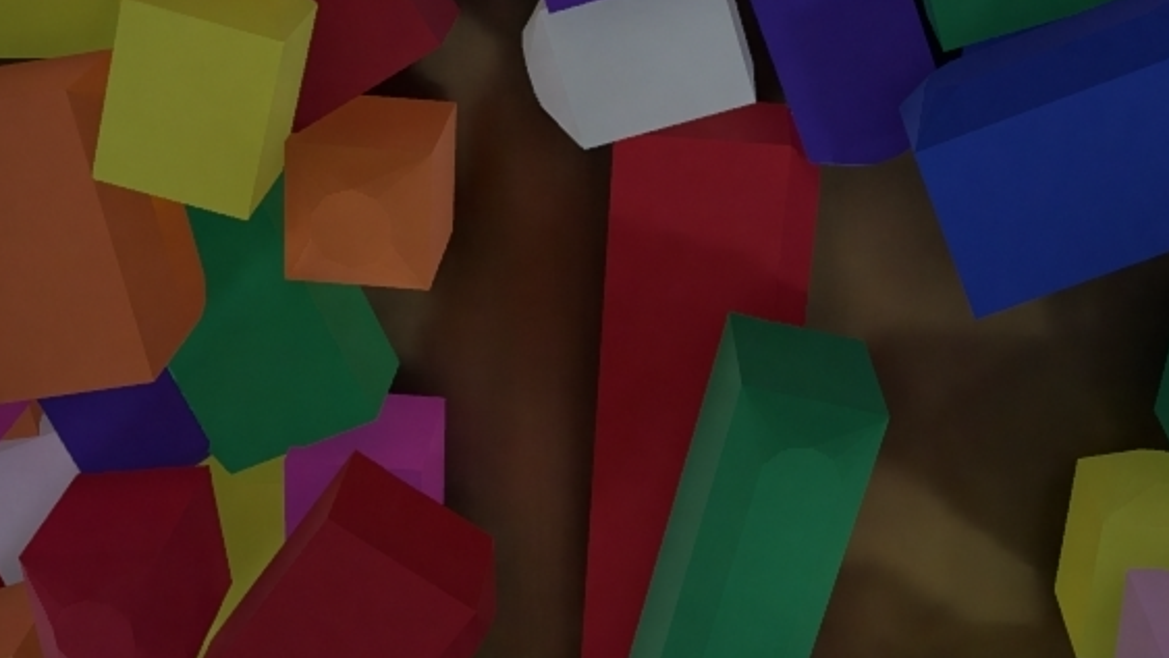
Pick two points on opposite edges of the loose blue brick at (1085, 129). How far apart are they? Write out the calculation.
Physical size: about 1.3 cm
Endpoints: (1048, 23), (1133, 263)
Size in the image = sqrt((1133 - 1048)^2 + (263 - 23)^2) = 255 px
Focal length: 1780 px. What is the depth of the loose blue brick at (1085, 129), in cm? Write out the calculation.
Distance = focal length * physical size / size in the image = 1780 * 1.3 / 255 = 9.1 cm
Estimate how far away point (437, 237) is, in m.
0.10
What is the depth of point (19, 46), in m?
0.10
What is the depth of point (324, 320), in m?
0.10
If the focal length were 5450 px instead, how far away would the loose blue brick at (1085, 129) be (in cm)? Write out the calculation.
Distance = focal length * physical size / size in the image = 5450 * 1.3 / 255 = 27.8 cm
